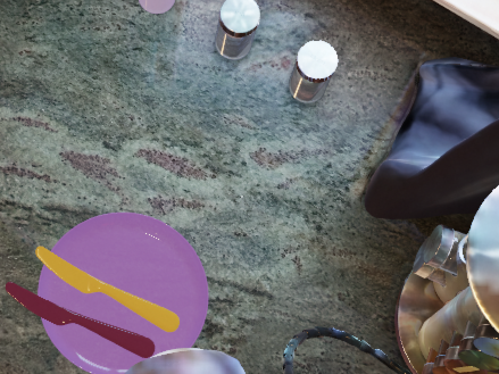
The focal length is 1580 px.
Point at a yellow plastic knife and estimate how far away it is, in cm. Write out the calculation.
Position in the image: (167, 321)
Endpoints: (36, 256), (177, 327)
Size in the image = sqrt((177 - 36)^2 + (327 - 256)^2) = 158 px
Actual size ≈ 17.1 cm
Distance = focal length * actual size / size in the image = 1580 * 17.1 / 158 = 171.0 cm
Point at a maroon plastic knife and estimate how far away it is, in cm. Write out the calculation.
Position in the image: (129, 343)
Endpoints: (6, 292), (153, 352)
Size in the image = sqrt((153 - 6)^2 + (352 - 292)^2) = 159 px
Actual size ≈ 17.1 cm
Distance = focal length * actual size / size in the image = 1580 * 17.1 / 159 = 169.9 cm
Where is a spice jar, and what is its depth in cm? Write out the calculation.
Position in the image: (301, 84)
Endpoints: (295, 63), (329, 79)
Size in the image = sqrt((329 - 295)^2 + (79 - 63)^2) = 38 px
Actual size ≈ 4.1 cm
Distance = focal length * actual size / size in the image = 1580 * 4.1 / 38 = 170.5 cm
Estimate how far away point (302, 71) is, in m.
1.703
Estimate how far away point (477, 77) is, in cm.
177.2
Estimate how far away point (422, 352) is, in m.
1.719
